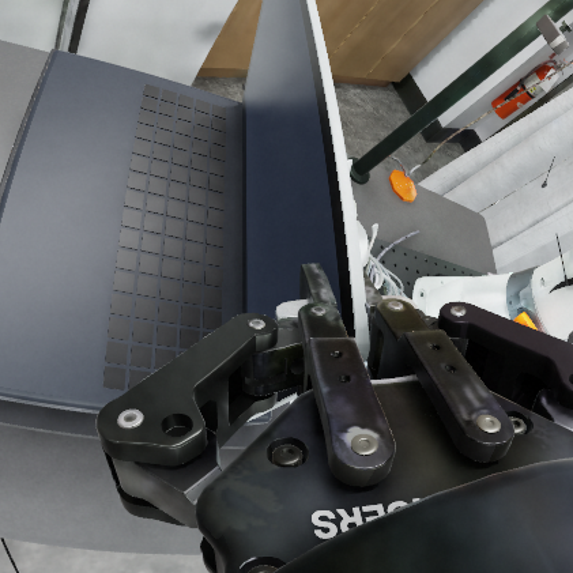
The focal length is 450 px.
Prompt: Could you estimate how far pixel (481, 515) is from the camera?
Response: 0.040 metres, roughly.

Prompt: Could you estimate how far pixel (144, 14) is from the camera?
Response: 1.112 metres, roughly.

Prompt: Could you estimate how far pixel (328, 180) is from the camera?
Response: 0.168 metres, roughly.

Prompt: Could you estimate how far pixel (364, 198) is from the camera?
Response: 0.734 metres, roughly.

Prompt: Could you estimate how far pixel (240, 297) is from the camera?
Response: 0.386 metres, roughly.

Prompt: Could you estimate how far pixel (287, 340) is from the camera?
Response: 0.126 metres, roughly.

